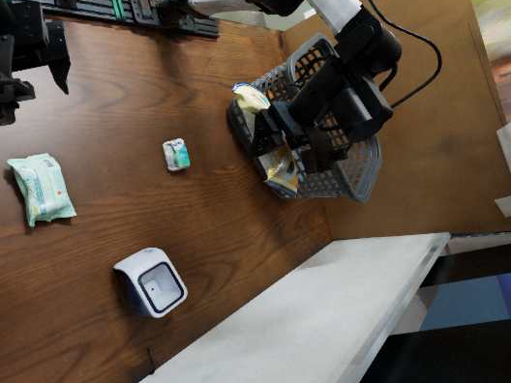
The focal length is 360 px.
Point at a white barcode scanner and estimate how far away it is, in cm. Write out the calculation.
Location: (147, 279)
Edge pixels: (131, 255), (164, 314)
Span in the image = sqrt((164 - 131)**2 + (314 - 255)**2) = 68 px
Real span ~ 13.5 cm
Distance from the camera = focal length * real span / span in the image = 360 * 13.5 / 68 = 71.5 cm
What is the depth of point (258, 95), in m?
0.661
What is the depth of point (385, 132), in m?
1.181
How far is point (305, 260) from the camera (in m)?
1.170
